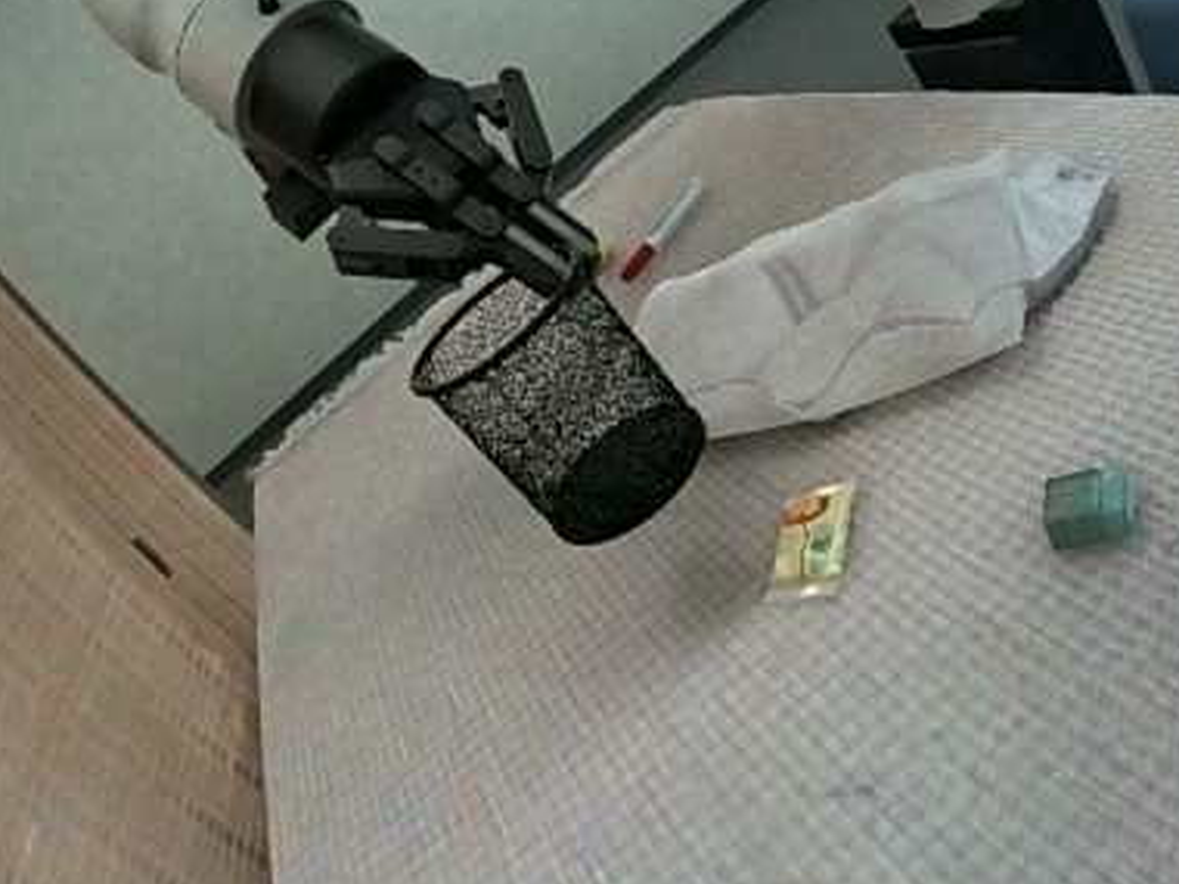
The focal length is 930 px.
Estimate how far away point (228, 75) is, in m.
0.41
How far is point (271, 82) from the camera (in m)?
0.41
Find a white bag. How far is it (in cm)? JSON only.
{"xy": [823, 361], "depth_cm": 45.8}
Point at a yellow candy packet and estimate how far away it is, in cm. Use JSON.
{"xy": [829, 510], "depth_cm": 40.6}
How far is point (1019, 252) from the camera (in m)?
0.42
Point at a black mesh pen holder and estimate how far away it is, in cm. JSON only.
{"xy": [637, 494], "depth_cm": 38.1}
